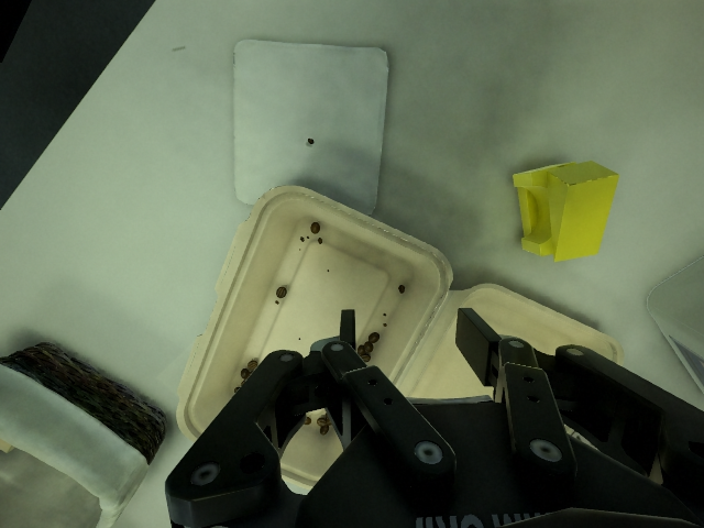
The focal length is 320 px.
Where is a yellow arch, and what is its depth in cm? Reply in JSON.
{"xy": [541, 235], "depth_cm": 23.3}
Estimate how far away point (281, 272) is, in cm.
28.5
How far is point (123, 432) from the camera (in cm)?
28.4
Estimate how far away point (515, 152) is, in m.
0.252
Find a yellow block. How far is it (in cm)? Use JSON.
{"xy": [590, 207], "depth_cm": 19.9}
